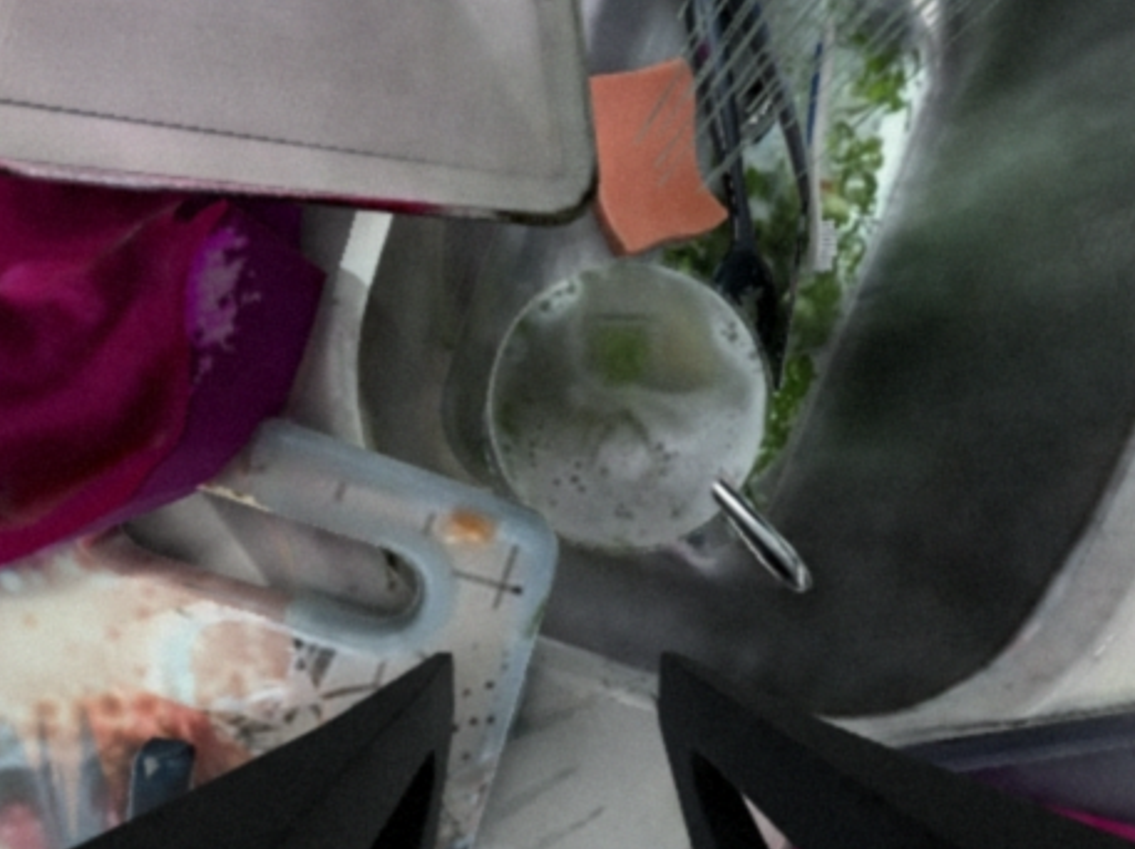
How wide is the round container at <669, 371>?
about 0.177 meters
